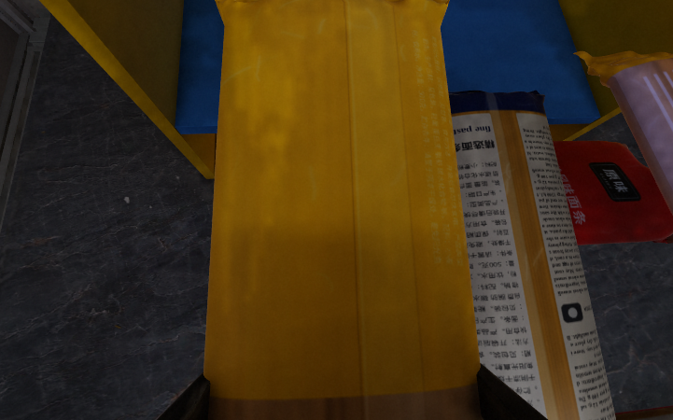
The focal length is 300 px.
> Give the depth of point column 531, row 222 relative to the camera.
It's about 15.5 centimetres away.
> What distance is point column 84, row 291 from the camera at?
Somewhere near 39.4 centimetres.
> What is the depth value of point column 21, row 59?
Maybe 51.2 centimetres.
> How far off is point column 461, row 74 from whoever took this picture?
Around 35.6 centimetres.
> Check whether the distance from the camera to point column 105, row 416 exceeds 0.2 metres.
Yep.
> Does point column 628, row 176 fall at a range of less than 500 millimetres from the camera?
Yep.
